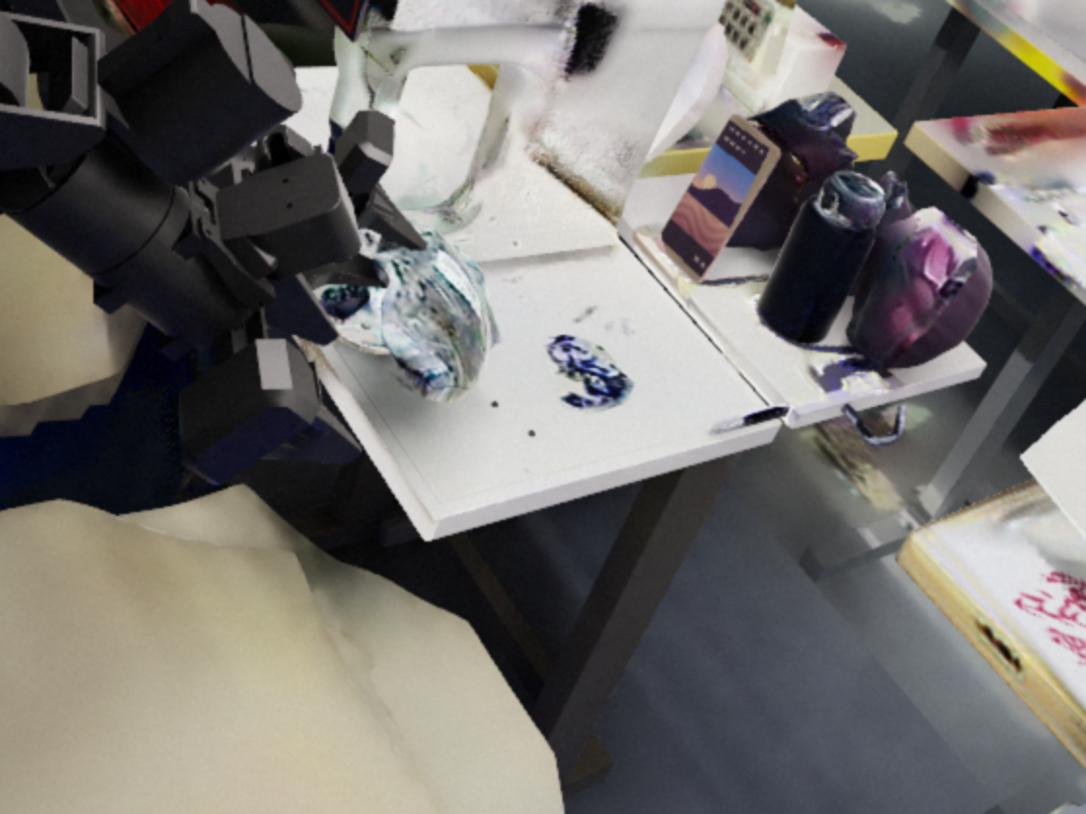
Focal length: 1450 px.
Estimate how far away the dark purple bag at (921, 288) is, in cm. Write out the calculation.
Real size ≈ 15.9 cm
Edge pixels: (902, 367), (941, 212)
Size in the image = √((941 - 902)² + (367 - 212)²) = 160 px
Distance from the camera = focal length × real size / size in the image = 1450 × 15.9 / 160 = 144.1 cm
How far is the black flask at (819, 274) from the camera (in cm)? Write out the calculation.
Real size ≈ 8.0 cm
Edge pixels: (778, 254), (850, 290)
Size in the image = √((850 - 778)² + (290 - 254)²) = 80 px
Distance from the camera = focal length × real size / size in the image = 1450 × 8.0 / 80 = 145.0 cm
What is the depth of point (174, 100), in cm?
60.3
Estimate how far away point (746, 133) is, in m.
1.461
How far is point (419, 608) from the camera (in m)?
1.302
